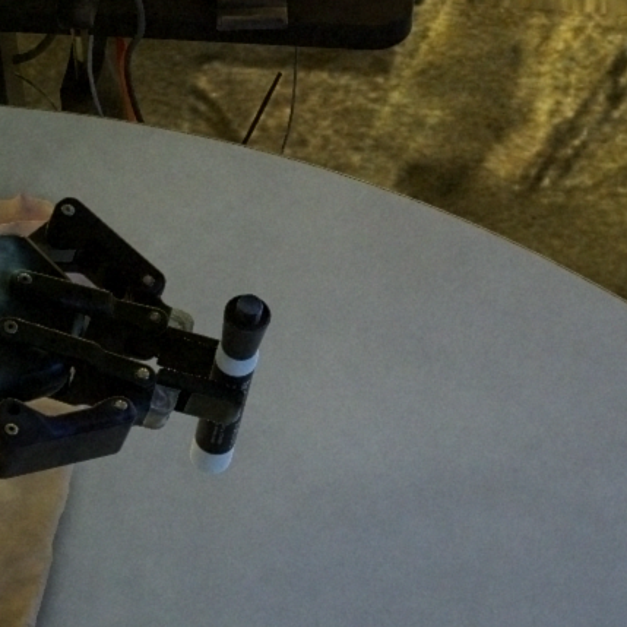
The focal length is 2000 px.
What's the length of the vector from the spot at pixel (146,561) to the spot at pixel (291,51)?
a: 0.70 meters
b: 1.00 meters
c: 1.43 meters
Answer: c: 1.43 meters
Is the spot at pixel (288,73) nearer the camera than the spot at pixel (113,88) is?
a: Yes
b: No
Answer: b: No
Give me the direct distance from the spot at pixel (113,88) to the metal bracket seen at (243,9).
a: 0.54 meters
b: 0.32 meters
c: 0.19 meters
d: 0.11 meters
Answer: d: 0.11 meters
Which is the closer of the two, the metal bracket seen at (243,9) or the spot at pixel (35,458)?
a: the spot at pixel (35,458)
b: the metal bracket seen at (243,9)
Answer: a: the spot at pixel (35,458)
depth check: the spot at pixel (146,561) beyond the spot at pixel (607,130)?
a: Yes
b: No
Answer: b: No
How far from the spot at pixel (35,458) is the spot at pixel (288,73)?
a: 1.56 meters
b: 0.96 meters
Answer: a: 1.56 meters
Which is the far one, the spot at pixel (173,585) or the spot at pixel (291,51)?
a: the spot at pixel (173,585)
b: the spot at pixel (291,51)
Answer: b: the spot at pixel (291,51)
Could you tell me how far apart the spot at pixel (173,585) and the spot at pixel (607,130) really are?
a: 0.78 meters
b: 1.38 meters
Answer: b: 1.38 meters
